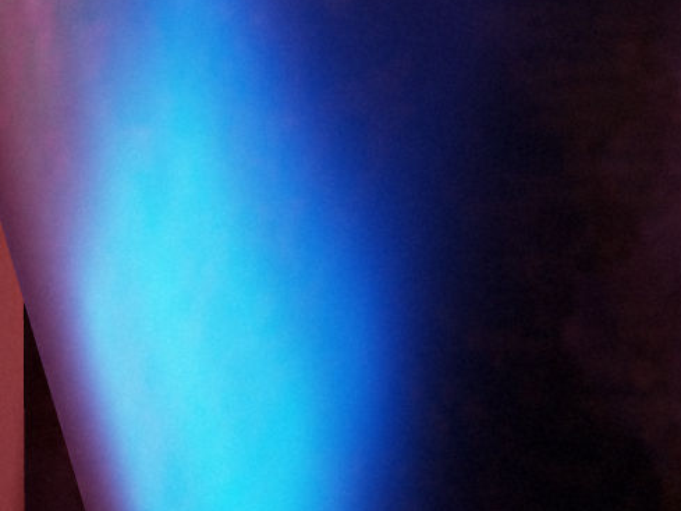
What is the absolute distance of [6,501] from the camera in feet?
0.40

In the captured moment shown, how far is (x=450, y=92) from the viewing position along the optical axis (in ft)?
0.12

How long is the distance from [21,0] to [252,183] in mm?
15

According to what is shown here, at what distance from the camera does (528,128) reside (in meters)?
0.04

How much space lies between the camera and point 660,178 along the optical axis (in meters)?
0.04

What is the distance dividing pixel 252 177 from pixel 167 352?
12 mm

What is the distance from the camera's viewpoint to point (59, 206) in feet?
0.17

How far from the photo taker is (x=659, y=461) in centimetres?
4.4

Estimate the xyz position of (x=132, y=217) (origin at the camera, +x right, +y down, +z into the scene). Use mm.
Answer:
(-10, -2, 47)

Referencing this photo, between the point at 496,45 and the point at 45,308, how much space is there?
3.4 centimetres

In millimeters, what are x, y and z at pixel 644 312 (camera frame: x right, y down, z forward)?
(12, 2, 41)

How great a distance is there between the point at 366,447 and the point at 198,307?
0.034 ft

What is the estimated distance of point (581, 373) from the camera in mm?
42

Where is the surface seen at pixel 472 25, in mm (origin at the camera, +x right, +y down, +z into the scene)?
(5, -8, 36)

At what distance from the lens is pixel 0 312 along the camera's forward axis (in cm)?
11.4

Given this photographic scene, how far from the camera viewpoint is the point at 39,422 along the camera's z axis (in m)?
0.15

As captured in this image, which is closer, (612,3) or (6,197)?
(612,3)

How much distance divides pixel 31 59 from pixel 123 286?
0.01 meters
